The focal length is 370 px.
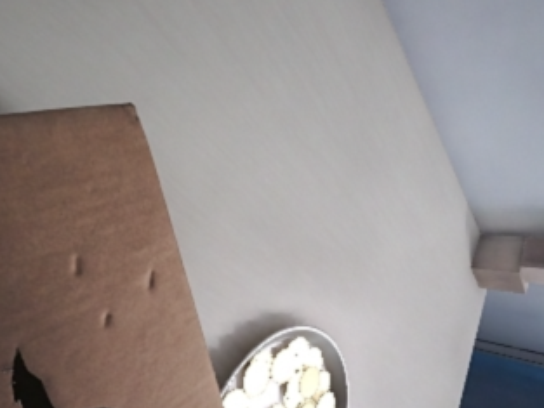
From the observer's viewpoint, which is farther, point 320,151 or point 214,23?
point 320,151

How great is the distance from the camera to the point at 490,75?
49.8 centimetres

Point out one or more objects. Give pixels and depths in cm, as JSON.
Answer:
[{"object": "gold coin", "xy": [278, 374], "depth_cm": 32.7}, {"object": "cube", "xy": [492, 252], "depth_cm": 71.8}, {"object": "light grey plate", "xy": [332, 358], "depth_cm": 38.0}]

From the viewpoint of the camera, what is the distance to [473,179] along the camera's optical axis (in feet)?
2.144

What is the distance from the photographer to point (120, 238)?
0.424 feet

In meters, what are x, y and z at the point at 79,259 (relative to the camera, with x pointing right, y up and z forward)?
(-0.065, -0.019, 0.119)

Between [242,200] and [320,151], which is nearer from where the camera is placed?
[242,200]

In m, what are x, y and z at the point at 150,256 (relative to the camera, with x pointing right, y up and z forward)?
(-0.047, -0.021, 0.137)

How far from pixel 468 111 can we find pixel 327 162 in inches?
11.00

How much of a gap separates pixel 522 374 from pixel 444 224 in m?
1.378

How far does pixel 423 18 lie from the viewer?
476mm

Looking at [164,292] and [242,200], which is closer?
[164,292]

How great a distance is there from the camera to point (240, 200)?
1.016ft

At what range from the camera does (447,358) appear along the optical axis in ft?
2.120

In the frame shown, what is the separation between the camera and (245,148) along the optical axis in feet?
1.035

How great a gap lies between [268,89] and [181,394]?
0.264 meters

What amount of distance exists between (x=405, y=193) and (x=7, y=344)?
501mm

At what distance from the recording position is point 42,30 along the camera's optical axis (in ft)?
0.688
